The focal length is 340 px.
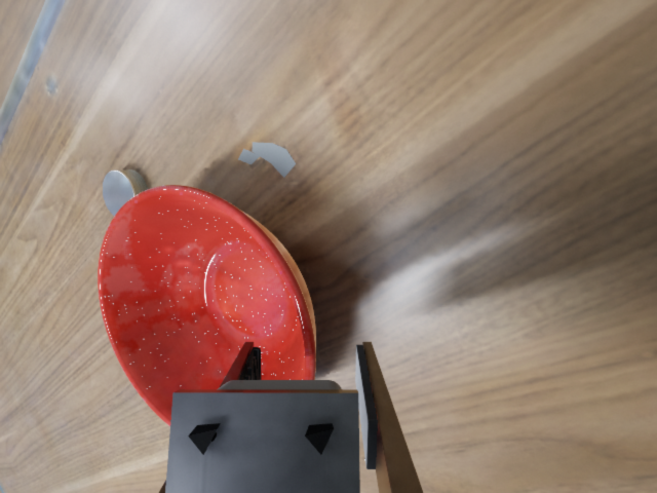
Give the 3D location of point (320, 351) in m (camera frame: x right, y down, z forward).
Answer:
(-0.005, 0.070, 0.228)

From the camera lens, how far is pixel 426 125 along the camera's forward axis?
170mm

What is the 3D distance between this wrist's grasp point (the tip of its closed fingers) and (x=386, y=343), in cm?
6.7

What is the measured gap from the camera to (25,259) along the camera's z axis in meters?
0.370

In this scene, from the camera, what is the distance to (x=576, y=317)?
0.525 feet

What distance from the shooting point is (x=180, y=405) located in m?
0.049

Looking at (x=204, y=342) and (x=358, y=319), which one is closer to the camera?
(x=358, y=319)

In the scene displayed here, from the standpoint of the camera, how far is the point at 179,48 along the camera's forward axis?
22.4 centimetres

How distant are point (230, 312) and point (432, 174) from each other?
0.170 meters

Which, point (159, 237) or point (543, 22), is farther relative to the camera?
point (159, 237)

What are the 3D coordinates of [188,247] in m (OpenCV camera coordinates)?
(-0.097, 0.000, 0.237)

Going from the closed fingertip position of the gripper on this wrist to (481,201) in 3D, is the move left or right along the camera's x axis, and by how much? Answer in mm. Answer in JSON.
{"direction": "right", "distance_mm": 84}

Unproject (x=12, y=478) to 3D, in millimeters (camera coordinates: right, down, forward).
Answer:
(-494, 362, 535)

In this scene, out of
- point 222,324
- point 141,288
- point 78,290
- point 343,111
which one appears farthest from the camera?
point 78,290

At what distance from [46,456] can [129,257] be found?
0.443 meters

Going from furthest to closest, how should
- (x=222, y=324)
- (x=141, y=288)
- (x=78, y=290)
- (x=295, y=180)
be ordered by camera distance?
(x=78, y=290)
(x=222, y=324)
(x=141, y=288)
(x=295, y=180)

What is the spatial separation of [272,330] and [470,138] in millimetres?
170

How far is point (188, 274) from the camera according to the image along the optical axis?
249 mm

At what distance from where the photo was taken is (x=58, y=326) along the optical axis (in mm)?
371

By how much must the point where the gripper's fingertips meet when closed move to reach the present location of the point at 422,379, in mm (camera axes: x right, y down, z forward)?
(64, 25, 45)

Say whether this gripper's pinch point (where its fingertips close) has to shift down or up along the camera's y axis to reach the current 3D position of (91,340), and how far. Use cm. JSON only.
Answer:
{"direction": "down", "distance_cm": 4.3}

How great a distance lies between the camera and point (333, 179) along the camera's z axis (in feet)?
0.648

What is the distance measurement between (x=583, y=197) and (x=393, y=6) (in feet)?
0.409

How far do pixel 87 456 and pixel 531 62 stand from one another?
563 mm

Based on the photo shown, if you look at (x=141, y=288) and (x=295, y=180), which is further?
(x=141, y=288)

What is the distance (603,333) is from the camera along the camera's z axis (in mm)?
157

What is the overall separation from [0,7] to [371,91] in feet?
1.150
